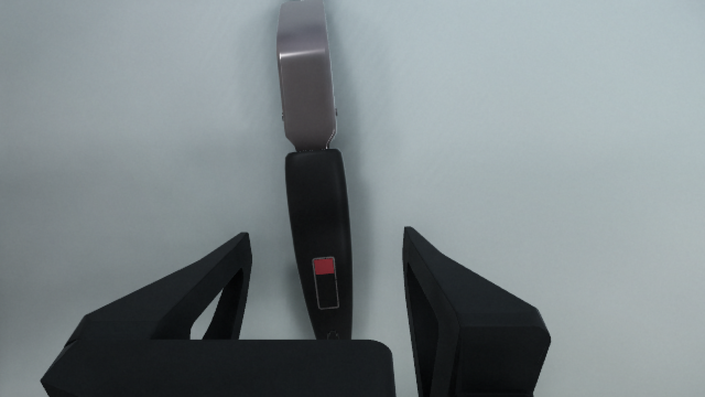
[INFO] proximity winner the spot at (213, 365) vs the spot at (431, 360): The spot at (213, 365).
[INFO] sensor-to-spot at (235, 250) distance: 155 mm.
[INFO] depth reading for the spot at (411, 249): 152 mm.
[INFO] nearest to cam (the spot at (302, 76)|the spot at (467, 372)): The spot at (467, 372).
